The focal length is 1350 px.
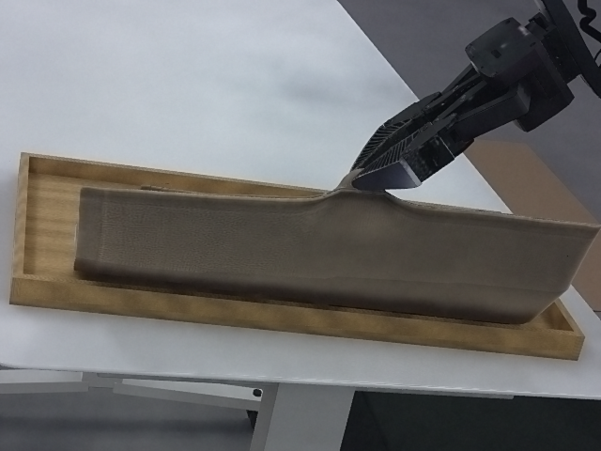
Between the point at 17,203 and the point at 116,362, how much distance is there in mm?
242

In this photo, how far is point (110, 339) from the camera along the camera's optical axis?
3.538 feet

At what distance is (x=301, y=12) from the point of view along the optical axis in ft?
6.829

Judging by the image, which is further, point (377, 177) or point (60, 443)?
point (60, 443)

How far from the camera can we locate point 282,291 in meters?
1.161

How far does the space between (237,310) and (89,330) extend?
0.413 feet

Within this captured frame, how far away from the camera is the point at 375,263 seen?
3.599ft

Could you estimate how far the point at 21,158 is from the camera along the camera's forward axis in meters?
1.303

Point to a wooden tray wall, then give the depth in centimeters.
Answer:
(413, 321), 116.5 centimeters

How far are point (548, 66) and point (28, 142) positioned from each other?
0.621m

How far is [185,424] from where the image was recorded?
7.929ft

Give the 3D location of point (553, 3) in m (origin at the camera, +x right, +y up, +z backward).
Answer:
(0.186, 0.163, -0.994)

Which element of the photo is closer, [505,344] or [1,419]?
[505,344]

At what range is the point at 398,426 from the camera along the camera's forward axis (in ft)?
6.324

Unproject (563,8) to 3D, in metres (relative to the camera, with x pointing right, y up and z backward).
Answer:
(0.194, 0.159, -0.997)

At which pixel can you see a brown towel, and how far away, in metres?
[315, 260], 1.088 metres

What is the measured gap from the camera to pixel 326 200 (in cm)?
105.1

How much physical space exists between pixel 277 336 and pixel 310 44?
87.2 cm

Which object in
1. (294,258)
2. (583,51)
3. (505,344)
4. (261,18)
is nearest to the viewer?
(583,51)
